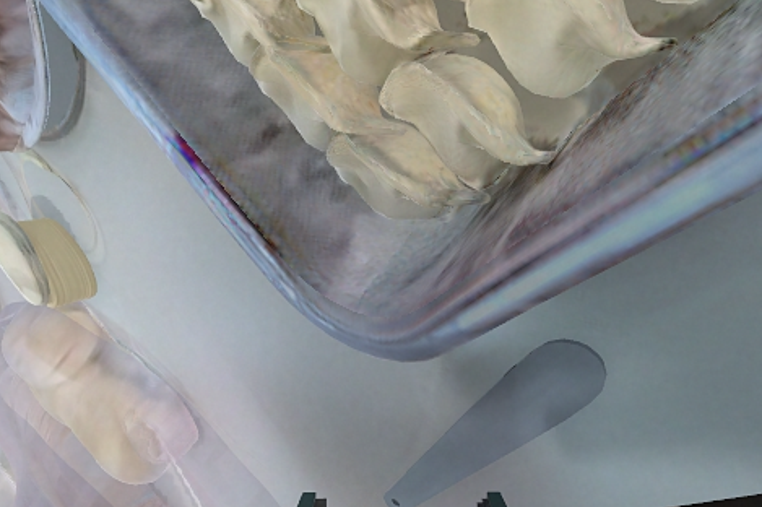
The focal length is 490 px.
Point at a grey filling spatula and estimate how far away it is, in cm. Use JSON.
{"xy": [528, 398], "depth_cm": 17.2}
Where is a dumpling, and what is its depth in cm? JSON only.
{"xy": [561, 28], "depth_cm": 9.0}
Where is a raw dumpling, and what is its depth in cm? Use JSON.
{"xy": [390, 26], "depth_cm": 10.8}
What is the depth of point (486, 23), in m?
0.105
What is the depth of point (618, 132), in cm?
9.2
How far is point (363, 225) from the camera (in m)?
0.154
